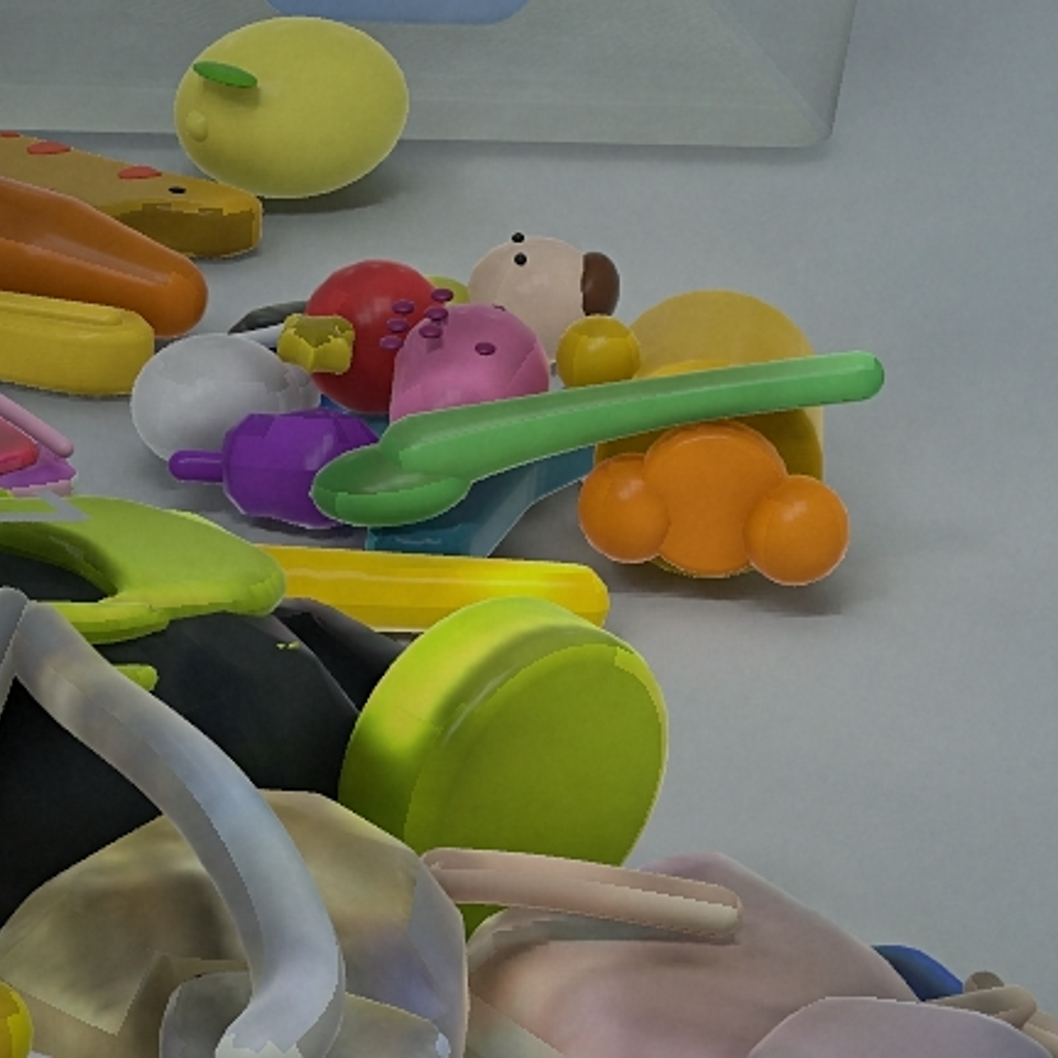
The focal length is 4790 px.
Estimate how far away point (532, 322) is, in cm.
96.8
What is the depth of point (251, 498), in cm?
87.8
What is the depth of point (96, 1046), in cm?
56.8
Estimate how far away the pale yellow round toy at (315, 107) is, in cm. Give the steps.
True size ≈ 5.4 cm
Endpoints: (174, 107), (408, 107)
Size in the image = 408 − 174 = 234 px
Distance = focal length × true size / size in the image = 4790 × 5.4 / 234 = 110.5 cm
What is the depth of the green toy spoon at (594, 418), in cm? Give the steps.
True size ≈ 9.7 cm
Endpoints: (311, 496), (837, 352)
Size in the image = √((837 − 311)² + (496 − 352)²) = 545 px
Distance = focal length × true size / size in the image = 4790 × 9.7 / 545 = 85.3 cm
